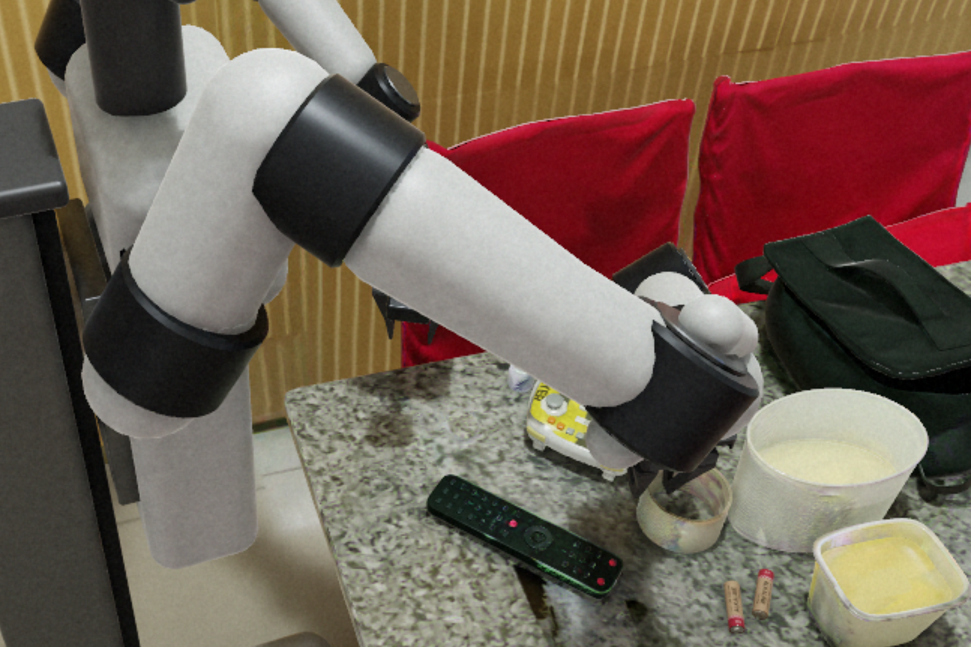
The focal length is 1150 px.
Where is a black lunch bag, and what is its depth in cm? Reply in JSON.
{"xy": [842, 290], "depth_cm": 122.8}
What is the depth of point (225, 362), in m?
0.656
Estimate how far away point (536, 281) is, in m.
0.596
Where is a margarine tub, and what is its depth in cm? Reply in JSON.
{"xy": [872, 562], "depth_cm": 104.7}
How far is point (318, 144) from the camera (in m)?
0.578
